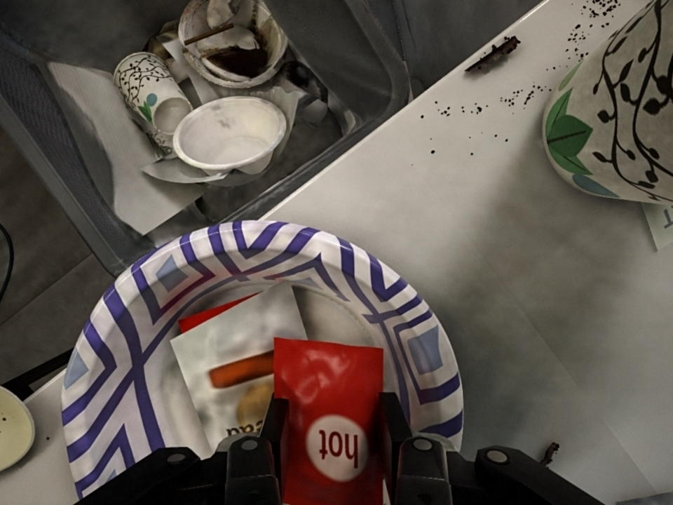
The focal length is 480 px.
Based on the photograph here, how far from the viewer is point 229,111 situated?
2.291 ft

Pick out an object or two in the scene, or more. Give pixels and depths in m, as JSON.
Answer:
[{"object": "paper bowl", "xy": [208, 133], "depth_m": 0.697}, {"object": "paper cup", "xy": [149, 90], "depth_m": 0.656}]

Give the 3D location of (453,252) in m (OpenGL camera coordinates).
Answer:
(0.051, 0.000, -0.208)

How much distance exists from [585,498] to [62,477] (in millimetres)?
213

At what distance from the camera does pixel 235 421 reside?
0.19 m

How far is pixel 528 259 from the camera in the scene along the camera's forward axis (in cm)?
20.9

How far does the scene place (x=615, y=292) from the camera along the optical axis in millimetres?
211

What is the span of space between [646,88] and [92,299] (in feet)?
3.78

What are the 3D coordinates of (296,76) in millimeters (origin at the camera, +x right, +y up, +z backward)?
(-60, 260, -703)

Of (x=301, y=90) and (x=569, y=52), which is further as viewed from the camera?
(x=301, y=90)

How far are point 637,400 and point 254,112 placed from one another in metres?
0.61

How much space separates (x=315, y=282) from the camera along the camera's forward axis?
189mm

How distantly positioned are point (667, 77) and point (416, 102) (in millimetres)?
99

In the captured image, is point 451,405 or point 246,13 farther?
point 246,13

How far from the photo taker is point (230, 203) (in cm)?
80.8

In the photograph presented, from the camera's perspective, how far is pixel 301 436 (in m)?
0.16

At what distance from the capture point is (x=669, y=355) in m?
0.21

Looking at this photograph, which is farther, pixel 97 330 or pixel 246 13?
pixel 246 13
